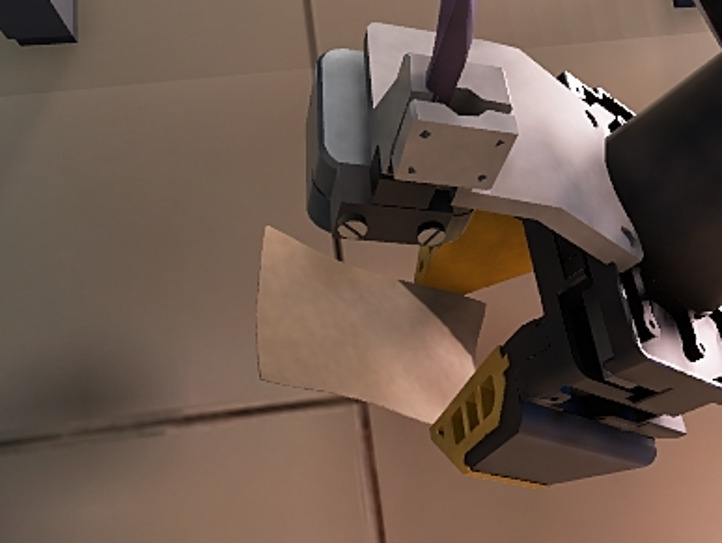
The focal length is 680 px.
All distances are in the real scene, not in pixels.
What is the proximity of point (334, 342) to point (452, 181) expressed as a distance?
107 millimetres

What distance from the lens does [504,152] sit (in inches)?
4.88

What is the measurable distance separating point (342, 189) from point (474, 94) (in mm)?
35

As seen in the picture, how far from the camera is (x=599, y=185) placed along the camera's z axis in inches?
6.53

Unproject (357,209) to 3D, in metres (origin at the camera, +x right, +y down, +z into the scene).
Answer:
(0.000, -0.013, 0.144)

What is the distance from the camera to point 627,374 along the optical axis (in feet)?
0.501

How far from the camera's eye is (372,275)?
0.820 feet

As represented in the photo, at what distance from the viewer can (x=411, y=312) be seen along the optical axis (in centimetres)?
25.6

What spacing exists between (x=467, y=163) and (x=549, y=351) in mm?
61

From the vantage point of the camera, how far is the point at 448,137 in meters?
0.121

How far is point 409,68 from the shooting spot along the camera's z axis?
0.125 m

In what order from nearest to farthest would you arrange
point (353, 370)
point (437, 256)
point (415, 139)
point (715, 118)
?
point (415, 139), point (715, 118), point (353, 370), point (437, 256)

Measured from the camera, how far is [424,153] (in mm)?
124

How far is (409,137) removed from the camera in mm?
120

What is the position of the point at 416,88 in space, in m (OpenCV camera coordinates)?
(0.010, -0.032, 0.122)

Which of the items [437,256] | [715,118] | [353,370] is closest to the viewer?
[715,118]

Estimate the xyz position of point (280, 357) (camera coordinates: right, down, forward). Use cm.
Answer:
(-2.4, 2.7, 20.8)

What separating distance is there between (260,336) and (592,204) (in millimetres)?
104

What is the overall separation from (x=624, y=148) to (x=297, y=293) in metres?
0.109

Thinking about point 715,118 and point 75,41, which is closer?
point 715,118

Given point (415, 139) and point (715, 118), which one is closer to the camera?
point (415, 139)
